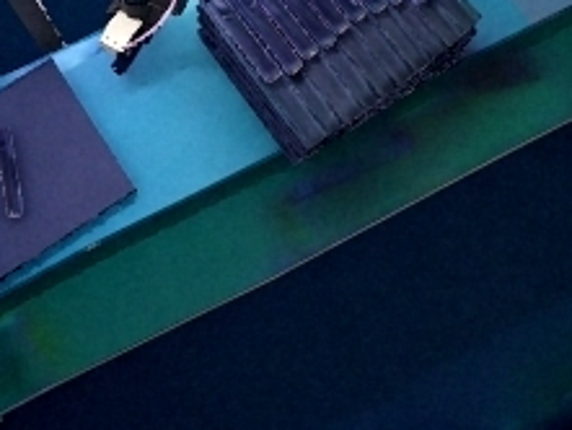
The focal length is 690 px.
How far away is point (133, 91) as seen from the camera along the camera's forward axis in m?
1.383

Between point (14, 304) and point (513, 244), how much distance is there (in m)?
1.479

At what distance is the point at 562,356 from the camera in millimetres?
2156

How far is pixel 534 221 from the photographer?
2224 mm

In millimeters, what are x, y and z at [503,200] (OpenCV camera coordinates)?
(641, -62, 2230)

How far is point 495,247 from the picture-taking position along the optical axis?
86.71 inches

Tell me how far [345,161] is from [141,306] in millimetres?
507

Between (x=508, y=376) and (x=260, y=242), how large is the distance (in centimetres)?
105.2

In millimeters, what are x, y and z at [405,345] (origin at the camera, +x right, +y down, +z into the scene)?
(321, 356, 2134)

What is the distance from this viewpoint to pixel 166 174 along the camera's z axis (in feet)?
4.447

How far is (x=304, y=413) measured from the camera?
6.831ft

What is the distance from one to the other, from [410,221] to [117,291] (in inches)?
43.10

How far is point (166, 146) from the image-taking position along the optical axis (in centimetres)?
136.6

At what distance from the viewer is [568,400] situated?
213.5 cm
